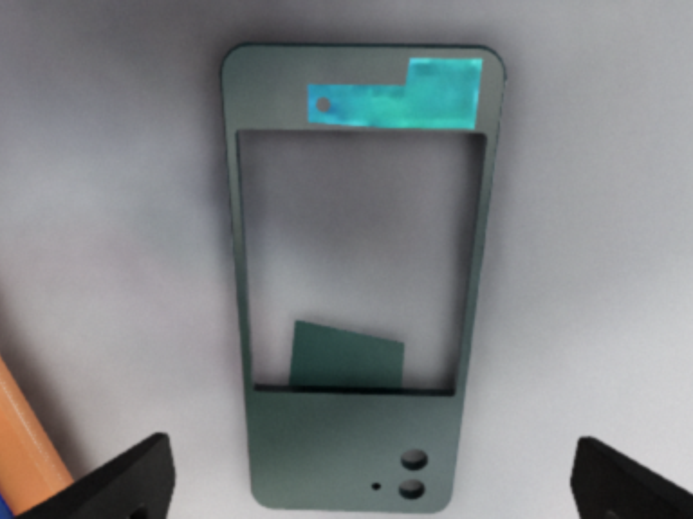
**Question:** Where along the depth axis is the point at <157, 150>, counting from the camera? In cm, please. Number only.
**Answer:** 14.2

**Question:** What is the depth value of the point at <36, 181>? In cm, please. Number only.
**Answer:** 14.6

**Question:** Is the point at <230, 60> more distant from the camera than 8 cm?
**Answer:** Yep.

**Question:** For my depth test, please say which of the point at <406, 411> and the point at <367, 49> is the farther object.
**Answer:** point at <406, 411>

**Question:** How far does the camera sit from the point at <520, 65>? In cm, please. Number only.
**Answer:** 13.2

